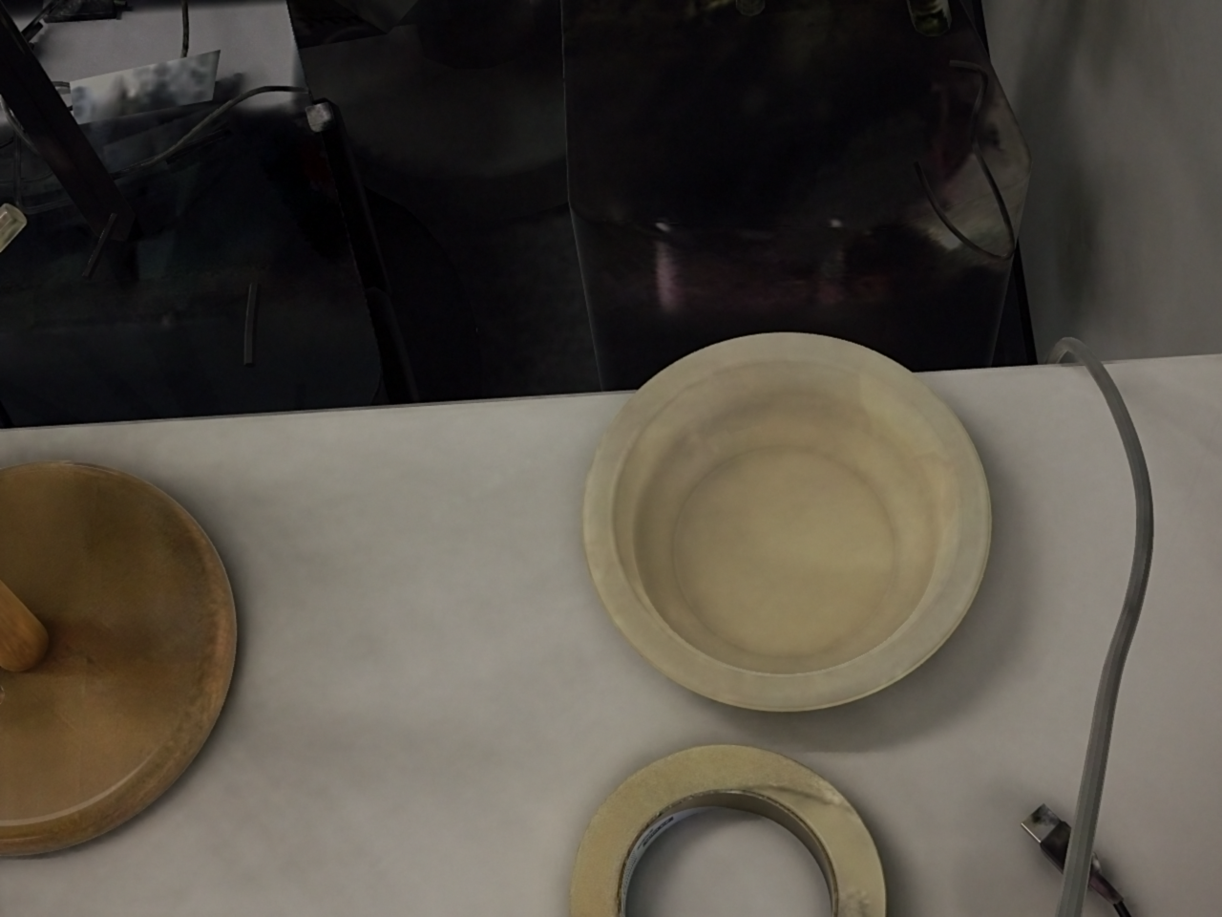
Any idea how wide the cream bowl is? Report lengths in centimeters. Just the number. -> 15.9
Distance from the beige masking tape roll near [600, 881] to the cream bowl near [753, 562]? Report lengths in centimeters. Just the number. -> 14.9
